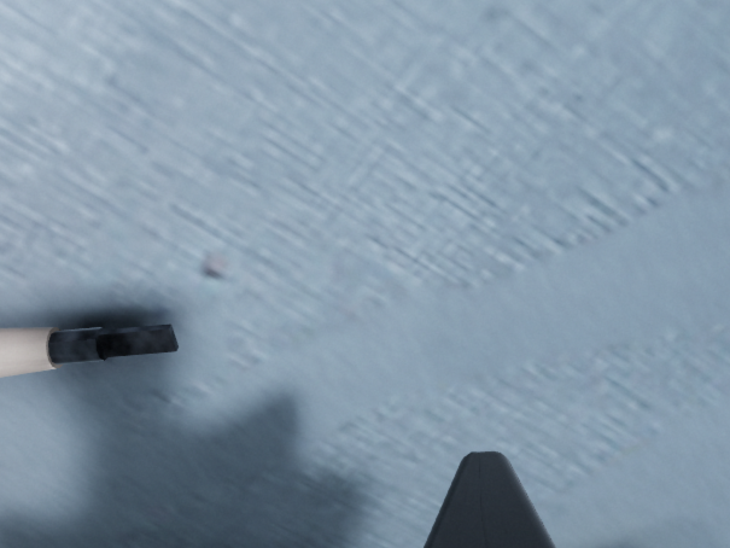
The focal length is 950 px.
- depth of the surface at (647,467): 26.1 cm.
- depth of the surface at (36,406): 26.7 cm.
- depth of the surface at (110,302): 24.6 cm.
